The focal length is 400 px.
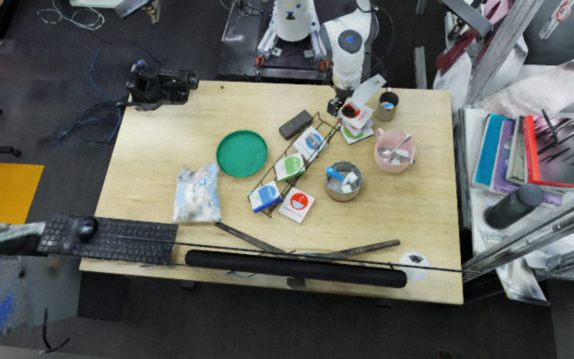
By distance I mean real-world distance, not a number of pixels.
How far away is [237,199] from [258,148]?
0.203 meters

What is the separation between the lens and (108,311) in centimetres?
186.1

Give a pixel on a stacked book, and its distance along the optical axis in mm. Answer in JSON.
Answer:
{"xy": [496, 181], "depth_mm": 1302}

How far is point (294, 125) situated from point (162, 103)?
1.712ft

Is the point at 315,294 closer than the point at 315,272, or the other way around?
the point at 315,272

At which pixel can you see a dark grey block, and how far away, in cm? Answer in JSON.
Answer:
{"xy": [286, 130], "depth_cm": 143.4}

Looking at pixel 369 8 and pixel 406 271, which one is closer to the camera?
pixel 369 8

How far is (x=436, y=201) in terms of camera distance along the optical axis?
52.26 inches

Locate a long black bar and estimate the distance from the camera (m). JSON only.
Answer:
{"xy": [269, 266], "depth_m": 0.888}

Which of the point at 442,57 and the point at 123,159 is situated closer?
the point at 123,159

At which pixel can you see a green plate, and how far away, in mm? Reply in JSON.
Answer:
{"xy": [232, 151], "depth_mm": 1446}

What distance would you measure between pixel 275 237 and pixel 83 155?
62.40 inches

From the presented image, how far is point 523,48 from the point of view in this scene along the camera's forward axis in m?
1.378

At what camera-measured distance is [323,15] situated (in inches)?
65.37

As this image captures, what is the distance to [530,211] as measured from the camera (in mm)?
1160

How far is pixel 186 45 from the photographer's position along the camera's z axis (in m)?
2.626

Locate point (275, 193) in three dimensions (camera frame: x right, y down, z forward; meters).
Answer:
(-0.037, 0.046, 1.323)

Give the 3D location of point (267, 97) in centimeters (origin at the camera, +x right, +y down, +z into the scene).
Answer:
(-7.3, -31.1, 153.0)

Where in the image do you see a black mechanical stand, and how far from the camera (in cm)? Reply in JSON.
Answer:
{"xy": [184, 82], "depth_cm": 145.5}

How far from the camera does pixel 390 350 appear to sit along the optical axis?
1.850 m

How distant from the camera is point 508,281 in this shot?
1.209 m

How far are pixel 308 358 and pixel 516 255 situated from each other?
1118 mm
